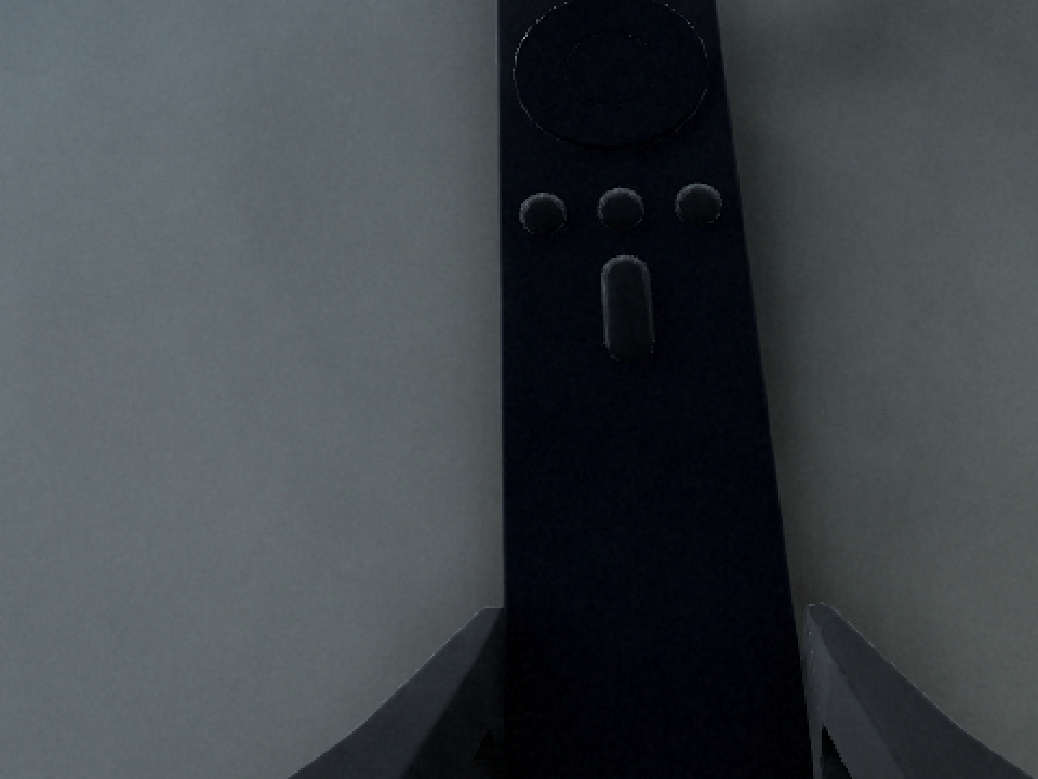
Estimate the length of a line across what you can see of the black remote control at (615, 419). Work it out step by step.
Real size ≈ 3.6 cm
Opposite edges: (501, 428), (769, 409)
Apparent size = √((769 - 501)² + (428 - 409)²) = 269 px
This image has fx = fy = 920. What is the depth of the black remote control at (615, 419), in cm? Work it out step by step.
Distance from the camera = focal length · real size / apparent size = 920 · 3.6 / 269 = 12.3 cm
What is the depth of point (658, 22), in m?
0.148
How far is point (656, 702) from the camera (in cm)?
11.1
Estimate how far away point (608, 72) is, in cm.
14.4
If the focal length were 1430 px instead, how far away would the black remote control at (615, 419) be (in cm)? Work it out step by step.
Distance from the camera = focal length · real size / apparent size = 1430 · 3.6 / 269 = 19.1 cm
